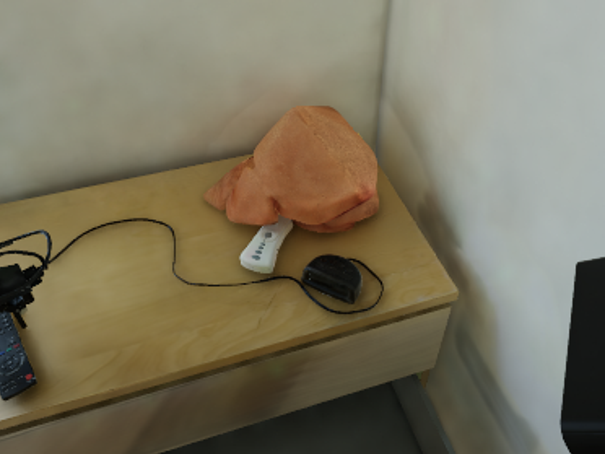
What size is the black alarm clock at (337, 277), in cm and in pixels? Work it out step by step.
Real size ≈ 9.7 cm
Edges: (309, 263), (360, 289)
Size in the image = √((360 − 309)² + (289 − 263)²) = 57 px
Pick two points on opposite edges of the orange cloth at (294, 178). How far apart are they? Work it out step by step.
Real size ≈ 23.1 cm
Edges: (259, 143), (345, 230)
Size in the image = √((345 − 259)² + (230 − 143)²) = 122 px
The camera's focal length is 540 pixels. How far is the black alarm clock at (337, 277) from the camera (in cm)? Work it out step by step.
Distance from the camera = focal length × real size ÷ size in the image = 540 × 9.7 ÷ 57 = 91.9 cm
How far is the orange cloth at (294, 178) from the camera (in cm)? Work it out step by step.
Distance from the camera = focal length × real size ÷ size in the image = 540 × 23.1 ÷ 122 = 102.2 cm
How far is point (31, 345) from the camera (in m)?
0.843
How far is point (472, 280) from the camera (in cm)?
100.6
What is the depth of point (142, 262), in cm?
96.5
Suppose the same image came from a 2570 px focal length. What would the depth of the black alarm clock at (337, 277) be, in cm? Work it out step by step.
Distance from the camera = focal length × real size ÷ size in the image = 2570 × 9.7 ÷ 57 = 437.4 cm
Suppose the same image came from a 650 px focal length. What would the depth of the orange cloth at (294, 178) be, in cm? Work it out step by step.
Distance from the camera = focal length × real size ÷ size in the image = 650 × 23.1 ÷ 122 = 123.1 cm
